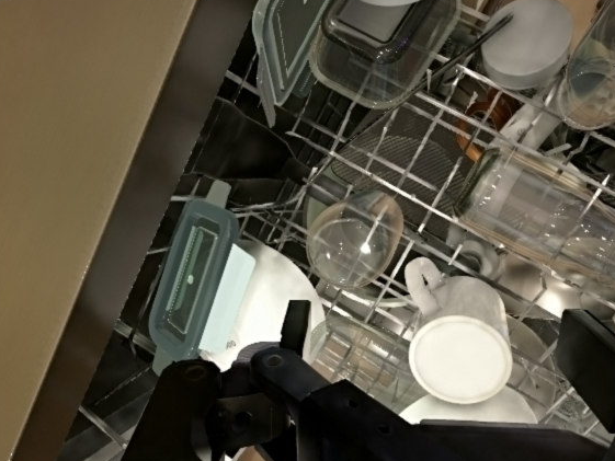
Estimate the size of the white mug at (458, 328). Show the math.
Physical size: about 12.1 cm
Edge pixels: (456, 276), (463, 403)
Size in the image = sqrt((463 - 456)^2 + (403 - 276)^2) = 127 px
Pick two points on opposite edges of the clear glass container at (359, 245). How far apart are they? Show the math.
Physical size: about 6.8 cm
Edge pixels: (326, 208), (386, 268)
Size in the image = sqrt((386 - 326)^2 + (268 - 208)^2) = 85 px
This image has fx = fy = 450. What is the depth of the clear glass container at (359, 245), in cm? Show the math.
Depth = focal length * physical size / size in the image = 450 * 6.8 / 85 = 36.0 cm
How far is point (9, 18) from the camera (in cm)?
18.7
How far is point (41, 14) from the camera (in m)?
0.183
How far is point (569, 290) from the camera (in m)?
0.534
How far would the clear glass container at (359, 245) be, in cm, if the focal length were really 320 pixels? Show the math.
Depth = focal length * physical size / size in the image = 320 * 6.8 / 85 = 25.6 cm
